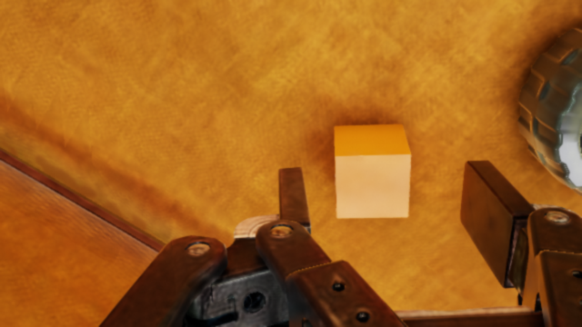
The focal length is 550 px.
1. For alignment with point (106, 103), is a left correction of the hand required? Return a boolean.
True
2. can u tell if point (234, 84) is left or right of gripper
Should be left.
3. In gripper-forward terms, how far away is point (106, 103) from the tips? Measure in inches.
1.9 in in the pointing direction.
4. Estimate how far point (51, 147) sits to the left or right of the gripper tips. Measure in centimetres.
Best guess: 12.4 cm left.
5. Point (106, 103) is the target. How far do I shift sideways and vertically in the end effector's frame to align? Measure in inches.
Move the gripper 3.8 in left and 0.6 in up.
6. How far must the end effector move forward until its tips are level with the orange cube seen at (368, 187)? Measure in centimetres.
Roughly 1.5 cm.
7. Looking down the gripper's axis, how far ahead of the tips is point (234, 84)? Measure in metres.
About 0.043 m.
